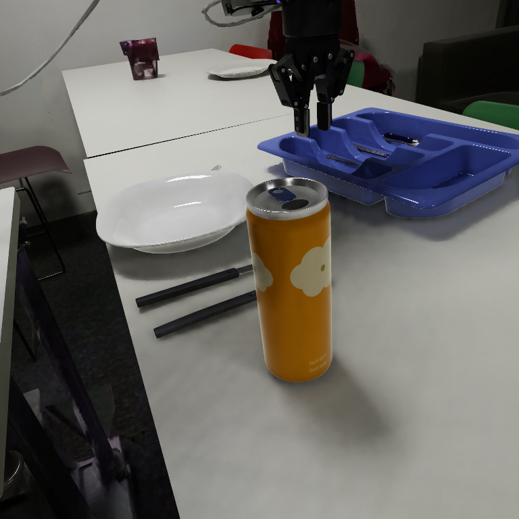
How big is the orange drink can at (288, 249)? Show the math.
Physical span ≈ 16.0 cm
Endpoints: (287, 177), (292, 381)
Span in the image = sqrt((292 - 287)^2 + (381 - 177)^2) = 204 px
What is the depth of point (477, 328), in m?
0.386
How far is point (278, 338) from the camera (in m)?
0.328
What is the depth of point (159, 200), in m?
0.646
